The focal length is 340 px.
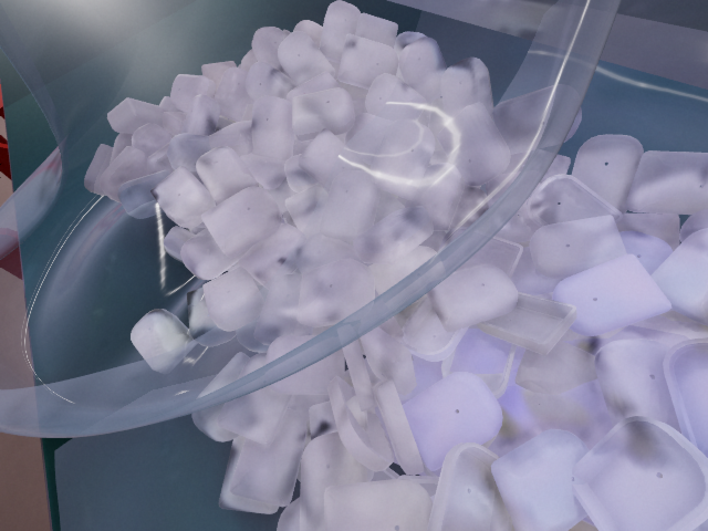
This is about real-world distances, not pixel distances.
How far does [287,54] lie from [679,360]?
8.63 inches

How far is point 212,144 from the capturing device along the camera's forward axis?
0.187 m

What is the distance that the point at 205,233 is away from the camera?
0.571ft

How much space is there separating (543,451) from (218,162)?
0.587ft

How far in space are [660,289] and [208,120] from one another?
23.2cm

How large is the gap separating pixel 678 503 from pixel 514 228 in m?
0.102

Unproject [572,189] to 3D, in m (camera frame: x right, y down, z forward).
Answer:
(0.091, -0.032, 0.142)

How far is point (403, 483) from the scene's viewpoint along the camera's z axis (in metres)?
0.099

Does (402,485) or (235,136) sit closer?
(402,485)

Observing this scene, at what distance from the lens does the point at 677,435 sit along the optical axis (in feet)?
0.264

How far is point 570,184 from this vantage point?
14.2cm

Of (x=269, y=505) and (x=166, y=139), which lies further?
(x=166, y=139)

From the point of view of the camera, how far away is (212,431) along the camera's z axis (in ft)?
0.422

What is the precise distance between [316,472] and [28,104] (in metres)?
0.558

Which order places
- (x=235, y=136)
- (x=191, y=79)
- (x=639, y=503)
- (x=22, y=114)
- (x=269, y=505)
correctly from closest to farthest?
(x=639, y=503)
(x=269, y=505)
(x=235, y=136)
(x=191, y=79)
(x=22, y=114)

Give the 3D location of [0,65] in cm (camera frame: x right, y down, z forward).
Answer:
(-54.7, -30.9, 52.8)

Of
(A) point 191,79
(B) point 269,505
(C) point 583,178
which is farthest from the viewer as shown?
(A) point 191,79

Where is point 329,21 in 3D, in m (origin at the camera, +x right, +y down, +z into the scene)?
(-0.014, -0.141, 0.198)

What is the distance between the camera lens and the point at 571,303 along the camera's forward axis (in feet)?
0.403

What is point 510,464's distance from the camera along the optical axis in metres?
0.096

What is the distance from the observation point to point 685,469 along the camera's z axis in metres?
0.081

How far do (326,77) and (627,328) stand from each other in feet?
0.606

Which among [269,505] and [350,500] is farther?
[269,505]
